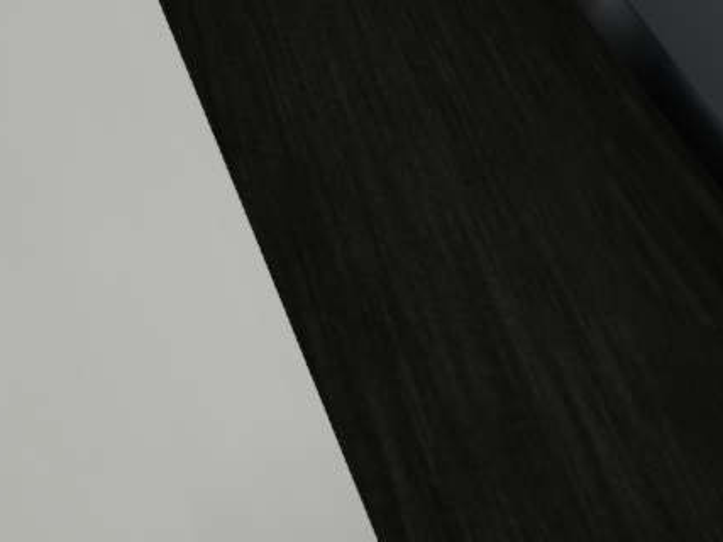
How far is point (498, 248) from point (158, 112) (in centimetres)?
101.0

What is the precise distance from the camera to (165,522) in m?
0.213

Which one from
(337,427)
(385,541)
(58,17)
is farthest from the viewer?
(337,427)

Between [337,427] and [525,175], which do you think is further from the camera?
[525,175]

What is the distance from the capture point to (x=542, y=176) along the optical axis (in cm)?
134.3

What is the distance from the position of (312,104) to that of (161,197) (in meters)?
1.097

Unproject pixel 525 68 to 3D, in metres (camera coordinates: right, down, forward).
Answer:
(0.326, -0.402, 1.476)

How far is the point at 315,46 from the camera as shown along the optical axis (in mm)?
1402

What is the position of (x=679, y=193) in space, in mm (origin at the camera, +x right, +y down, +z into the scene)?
(588, -142, 1383)

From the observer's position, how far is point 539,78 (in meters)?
1.468

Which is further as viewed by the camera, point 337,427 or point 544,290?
point 544,290

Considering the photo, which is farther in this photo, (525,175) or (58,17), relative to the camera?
(525,175)

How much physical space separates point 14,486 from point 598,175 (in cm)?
129.9

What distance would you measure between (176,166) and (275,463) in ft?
0.387

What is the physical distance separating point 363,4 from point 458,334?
0.733 m

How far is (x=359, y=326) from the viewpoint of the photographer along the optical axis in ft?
3.698

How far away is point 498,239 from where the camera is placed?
4.121 feet

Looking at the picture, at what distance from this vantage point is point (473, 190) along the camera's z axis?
129.9cm

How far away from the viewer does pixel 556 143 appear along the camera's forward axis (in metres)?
1.391

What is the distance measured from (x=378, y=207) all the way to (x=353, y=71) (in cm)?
30.7

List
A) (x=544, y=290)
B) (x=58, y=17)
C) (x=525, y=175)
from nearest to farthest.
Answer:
(x=58, y=17)
(x=544, y=290)
(x=525, y=175)

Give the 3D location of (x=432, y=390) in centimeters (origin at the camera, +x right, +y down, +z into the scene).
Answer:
(10.5, 17.7, 109.7)

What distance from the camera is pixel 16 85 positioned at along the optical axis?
28.0cm
